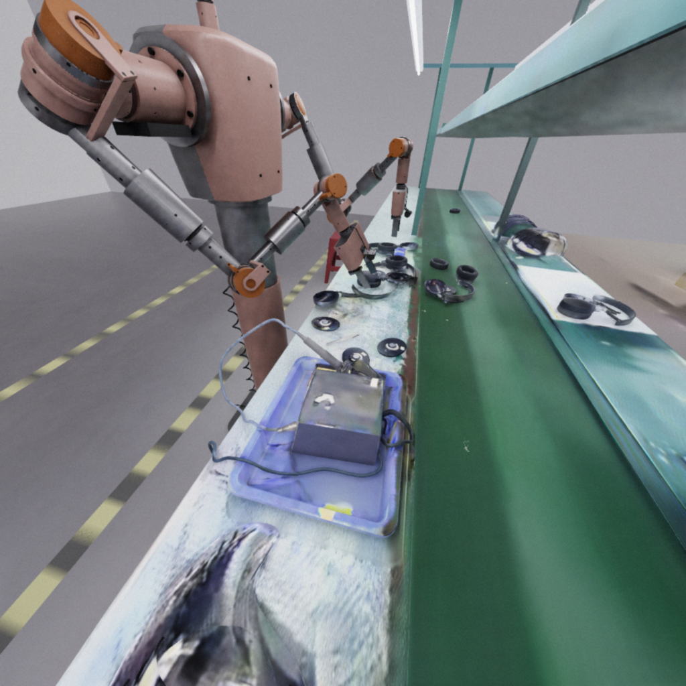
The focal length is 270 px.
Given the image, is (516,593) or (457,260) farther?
(457,260)

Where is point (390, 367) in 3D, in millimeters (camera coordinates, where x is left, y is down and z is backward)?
(-131, 68, -740)

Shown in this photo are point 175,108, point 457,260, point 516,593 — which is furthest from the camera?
point 457,260

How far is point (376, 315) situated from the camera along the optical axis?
955 millimetres

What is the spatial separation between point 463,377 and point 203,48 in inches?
35.53

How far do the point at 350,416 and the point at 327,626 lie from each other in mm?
271

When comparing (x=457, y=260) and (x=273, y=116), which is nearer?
(x=273, y=116)

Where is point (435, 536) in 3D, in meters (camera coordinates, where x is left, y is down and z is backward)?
(-0.148, 0.311, -0.428)

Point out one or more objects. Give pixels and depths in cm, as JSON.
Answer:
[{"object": "grey soldering station", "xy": [330, 433], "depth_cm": 46.6}, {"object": "blue plastic tray", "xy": [307, 491], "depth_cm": 47.2}, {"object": "black headphones", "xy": [333, 295], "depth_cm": 103.1}, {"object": "black headphone", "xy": [396, 260], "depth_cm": 129.9}]

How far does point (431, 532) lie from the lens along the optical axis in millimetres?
432

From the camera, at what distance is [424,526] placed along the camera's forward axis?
17.27 inches

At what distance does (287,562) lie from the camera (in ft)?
1.298

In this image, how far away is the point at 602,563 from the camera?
0.408 metres

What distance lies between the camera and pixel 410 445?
0.554 m

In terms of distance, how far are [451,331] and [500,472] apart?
1.558ft

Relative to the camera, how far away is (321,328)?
2.841 ft

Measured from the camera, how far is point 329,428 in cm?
45.8

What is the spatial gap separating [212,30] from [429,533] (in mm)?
982
